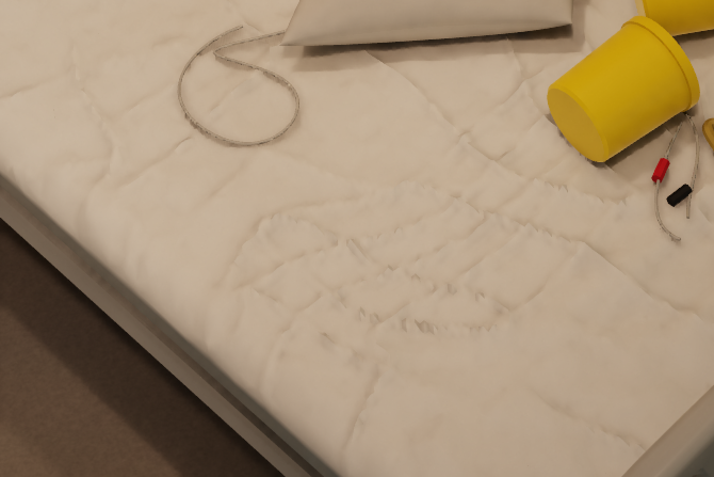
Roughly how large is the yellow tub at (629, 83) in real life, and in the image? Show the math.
True size: about 17.6 cm
Edges: (562, 133), (681, 48)
Apparent size = sqrt((681 - 562)^2 + (133 - 48)^2) = 146 px
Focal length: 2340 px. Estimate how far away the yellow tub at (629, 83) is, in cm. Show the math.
Distance from the camera = focal length * true size / apparent size = 2340 * 17.6 / 146 = 282.1 cm
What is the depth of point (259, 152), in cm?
280.0
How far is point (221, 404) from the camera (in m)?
2.759
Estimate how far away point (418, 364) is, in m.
2.584
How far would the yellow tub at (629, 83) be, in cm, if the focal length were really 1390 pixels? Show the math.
Distance from the camera = focal length * true size / apparent size = 1390 * 17.6 / 146 = 167.6 cm
